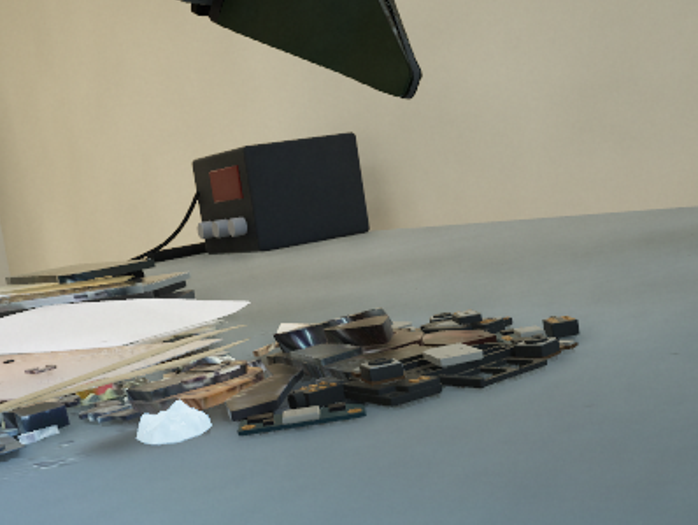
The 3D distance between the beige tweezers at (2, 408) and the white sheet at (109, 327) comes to twenty-two centimetres.
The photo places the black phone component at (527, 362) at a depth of twenty-seven centimetres.
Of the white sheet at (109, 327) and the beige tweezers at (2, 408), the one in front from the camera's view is the beige tweezers.
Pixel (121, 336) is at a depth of forty-six centimetres.
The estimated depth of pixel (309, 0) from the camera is forty-one centimetres.
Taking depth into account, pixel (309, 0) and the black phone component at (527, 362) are twenty centimetres apart.
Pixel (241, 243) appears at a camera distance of one hundred five centimetres.
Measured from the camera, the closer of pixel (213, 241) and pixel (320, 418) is pixel (320, 418).
